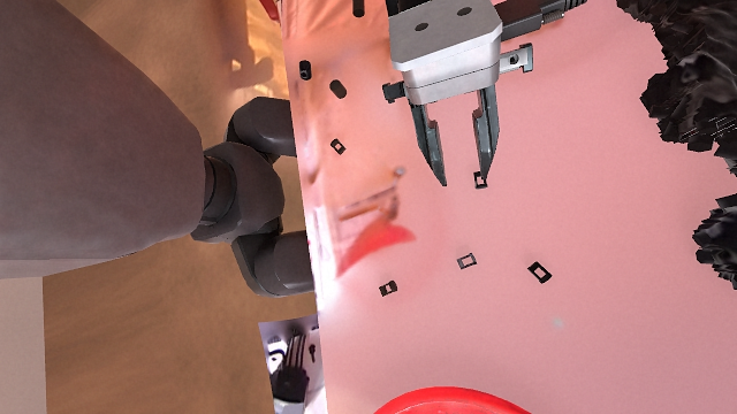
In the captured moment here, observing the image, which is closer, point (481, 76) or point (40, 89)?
point (481, 76)

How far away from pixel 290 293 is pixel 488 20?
1.289 ft

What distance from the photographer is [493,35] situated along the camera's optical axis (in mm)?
112

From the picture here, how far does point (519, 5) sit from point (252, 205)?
0.349m

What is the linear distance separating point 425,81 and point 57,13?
0.257 metres

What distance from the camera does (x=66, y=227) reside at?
0.588 ft

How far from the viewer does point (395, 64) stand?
12.5 centimetres

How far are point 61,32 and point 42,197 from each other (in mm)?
114

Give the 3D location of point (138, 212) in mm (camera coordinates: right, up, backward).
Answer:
(-182, -4, -225)

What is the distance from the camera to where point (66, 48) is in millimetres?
189

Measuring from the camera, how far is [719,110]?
0.620ft

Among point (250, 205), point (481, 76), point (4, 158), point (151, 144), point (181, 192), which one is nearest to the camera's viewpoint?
point (481, 76)

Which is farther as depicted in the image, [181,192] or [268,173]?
[268,173]

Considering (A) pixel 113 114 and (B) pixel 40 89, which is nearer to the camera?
(B) pixel 40 89

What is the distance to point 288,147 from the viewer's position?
1.547 ft

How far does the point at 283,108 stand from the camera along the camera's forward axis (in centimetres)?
46.6

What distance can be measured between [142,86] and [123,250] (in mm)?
143

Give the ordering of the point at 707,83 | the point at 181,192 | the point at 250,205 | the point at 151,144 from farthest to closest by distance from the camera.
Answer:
the point at 250,205, the point at 181,192, the point at 151,144, the point at 707,83

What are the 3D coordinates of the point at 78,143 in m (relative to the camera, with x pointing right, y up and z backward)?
(-0.187, 0.041, -0.184)

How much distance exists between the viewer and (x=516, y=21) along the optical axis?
0.385ft

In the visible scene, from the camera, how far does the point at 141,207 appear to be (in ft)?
0.743

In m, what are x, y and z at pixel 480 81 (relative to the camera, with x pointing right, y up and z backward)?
(0.051, 0.058, -0.130)

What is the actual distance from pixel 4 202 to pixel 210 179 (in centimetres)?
19.4
